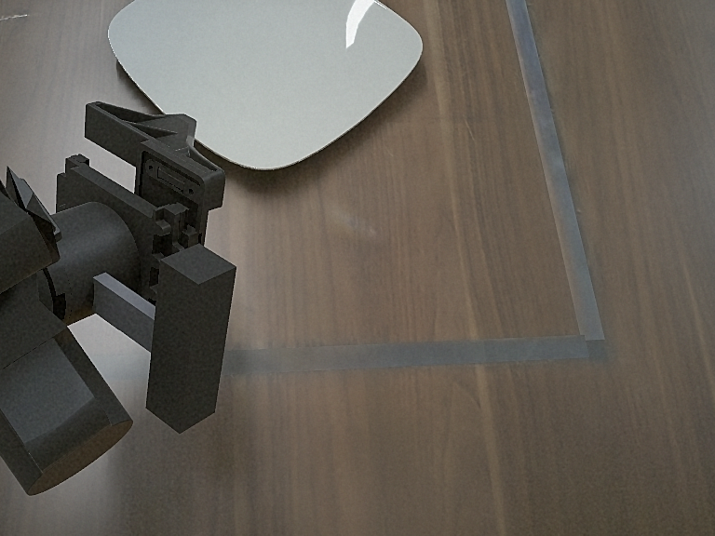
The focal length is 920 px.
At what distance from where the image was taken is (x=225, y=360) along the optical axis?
0.65 metres

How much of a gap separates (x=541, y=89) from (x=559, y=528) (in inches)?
14.46

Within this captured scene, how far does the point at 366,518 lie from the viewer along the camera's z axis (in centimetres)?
61.1

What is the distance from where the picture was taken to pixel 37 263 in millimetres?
374

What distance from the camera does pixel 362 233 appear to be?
70.9 cm

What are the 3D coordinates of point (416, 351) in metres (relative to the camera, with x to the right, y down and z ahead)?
(0.043, 0.060, 0.670)

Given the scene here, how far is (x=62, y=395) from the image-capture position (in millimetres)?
390

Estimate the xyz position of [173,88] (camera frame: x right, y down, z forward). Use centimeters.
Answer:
(-14.8, -14.4, 73.5)

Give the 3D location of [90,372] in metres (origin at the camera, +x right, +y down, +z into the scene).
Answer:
(-0.124, 0.049, 0.424)

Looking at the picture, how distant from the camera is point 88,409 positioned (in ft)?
1.28

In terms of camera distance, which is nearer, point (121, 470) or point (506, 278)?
point (121, 470)

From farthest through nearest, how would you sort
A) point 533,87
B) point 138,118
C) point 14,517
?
1. point 533,87
2. point 14,517
3. point 138,118

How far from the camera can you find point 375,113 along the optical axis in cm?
76.1

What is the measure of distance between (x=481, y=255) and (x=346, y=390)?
15.4 centimetres

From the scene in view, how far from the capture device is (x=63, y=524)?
0.58 m

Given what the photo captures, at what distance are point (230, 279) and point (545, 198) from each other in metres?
0.38

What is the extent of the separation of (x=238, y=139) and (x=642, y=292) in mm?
332

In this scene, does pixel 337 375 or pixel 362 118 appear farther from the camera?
pixel 362 118

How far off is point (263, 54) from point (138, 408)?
31.8cm

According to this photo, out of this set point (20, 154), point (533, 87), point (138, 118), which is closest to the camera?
point (138, 118)

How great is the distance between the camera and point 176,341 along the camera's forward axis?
0.43m

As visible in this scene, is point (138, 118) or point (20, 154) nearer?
point (138, 118)

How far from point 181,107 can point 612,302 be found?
36.7cm
